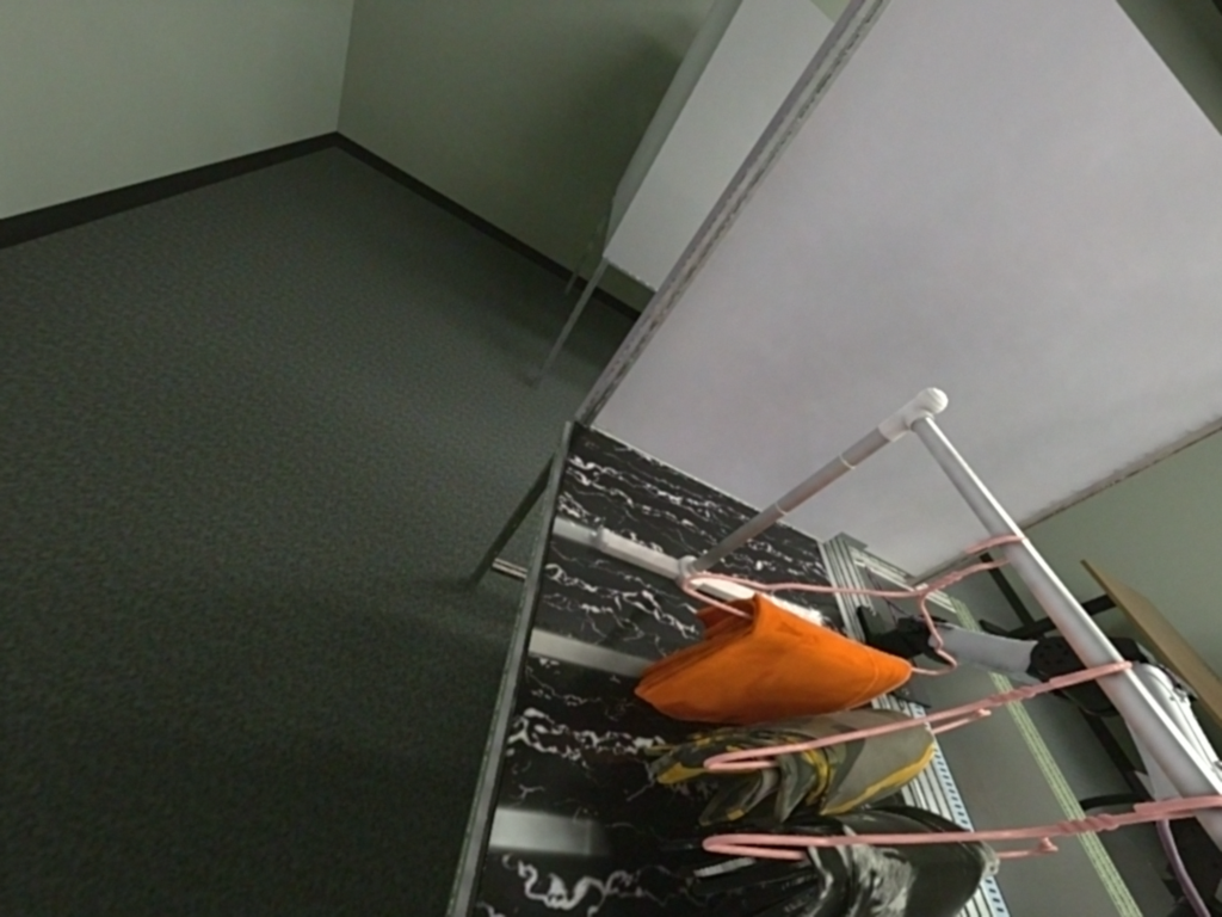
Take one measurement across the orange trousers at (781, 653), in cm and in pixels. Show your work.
Actual size ≈ 26.5 cm
Edge pixels: (641, 673), (861, 643)
Apparent size = √((861 − 641)² + (673 − 643)²) = 222 px
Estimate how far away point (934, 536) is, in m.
1.159
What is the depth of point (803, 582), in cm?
102.3
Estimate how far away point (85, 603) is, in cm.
96.6
